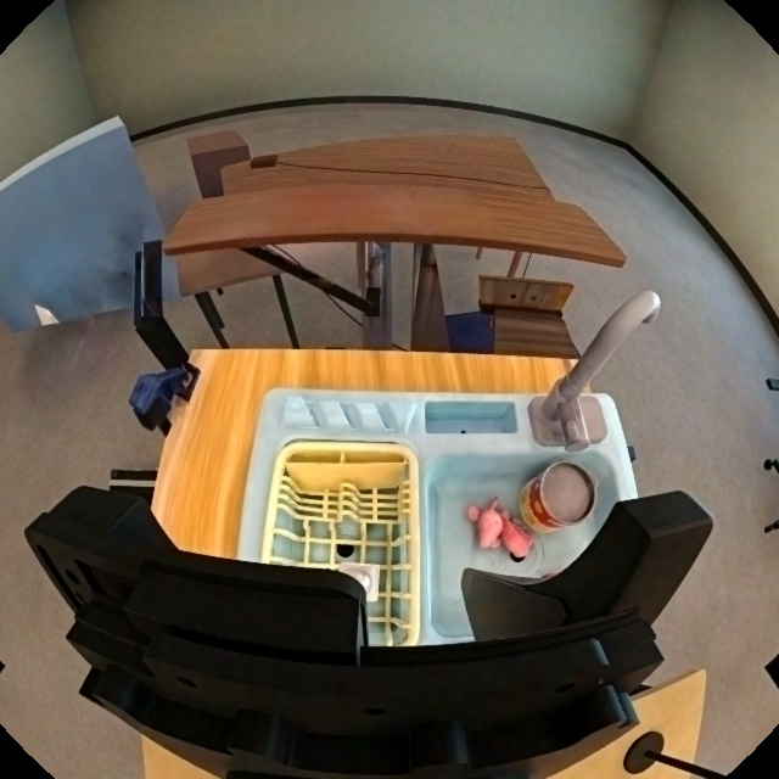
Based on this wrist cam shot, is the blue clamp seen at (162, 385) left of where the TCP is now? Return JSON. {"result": true}
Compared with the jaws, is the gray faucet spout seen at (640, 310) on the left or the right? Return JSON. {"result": "right"}
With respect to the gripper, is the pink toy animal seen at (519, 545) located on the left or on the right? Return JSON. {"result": "right"}
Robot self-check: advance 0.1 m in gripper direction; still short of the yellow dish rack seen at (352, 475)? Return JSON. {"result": true}
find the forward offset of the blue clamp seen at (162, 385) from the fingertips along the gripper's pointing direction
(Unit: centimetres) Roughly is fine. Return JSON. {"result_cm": 24}
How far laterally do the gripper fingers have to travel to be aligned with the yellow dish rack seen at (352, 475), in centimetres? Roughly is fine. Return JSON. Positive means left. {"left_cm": 3}
